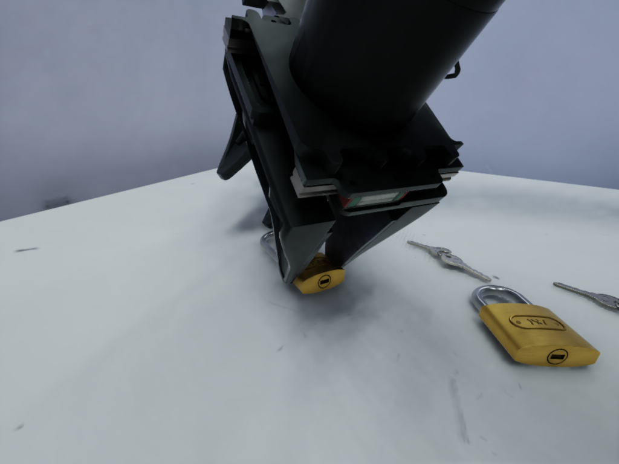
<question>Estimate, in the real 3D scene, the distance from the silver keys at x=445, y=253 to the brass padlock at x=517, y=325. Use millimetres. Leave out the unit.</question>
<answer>89</answer>
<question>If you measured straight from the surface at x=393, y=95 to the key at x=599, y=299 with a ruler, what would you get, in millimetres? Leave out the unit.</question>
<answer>193</answer>
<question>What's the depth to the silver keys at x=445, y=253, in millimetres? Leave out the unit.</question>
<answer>227</answer>
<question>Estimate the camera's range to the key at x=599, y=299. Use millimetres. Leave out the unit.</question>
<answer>187</answer>
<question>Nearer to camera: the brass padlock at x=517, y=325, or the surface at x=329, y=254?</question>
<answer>brass padlock at x=517, y=325</answer>
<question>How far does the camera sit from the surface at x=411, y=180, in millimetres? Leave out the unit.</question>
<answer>119</answer>
